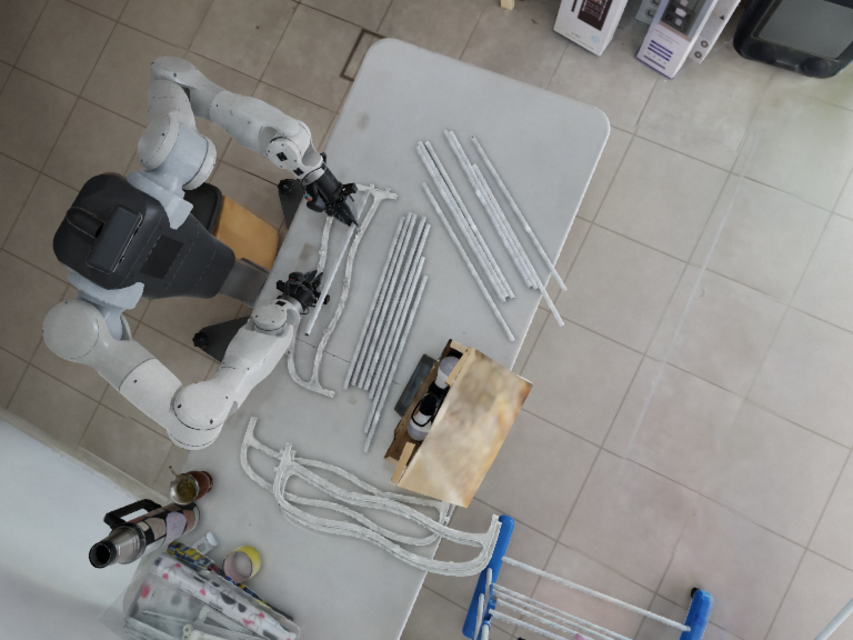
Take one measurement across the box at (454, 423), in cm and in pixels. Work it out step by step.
Physical span: about 33.4 cm
Opposite edges: (417, 492), (491, 359)
Span in the image = sqrt((491 - 417)^2 + (492 - 359)^2) = 152 px
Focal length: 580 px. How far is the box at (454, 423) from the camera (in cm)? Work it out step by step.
Depth = focal length * physical span / span in the image = 580 * 33.4 / 152 = 127.4 cm
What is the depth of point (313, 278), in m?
1.614
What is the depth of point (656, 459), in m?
2.108
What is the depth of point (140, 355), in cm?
114.3
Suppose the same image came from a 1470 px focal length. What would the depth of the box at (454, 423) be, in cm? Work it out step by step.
Depth = focal length * physical span / span in the image = 1470 * 33.4 / 152 = 323.0 cm
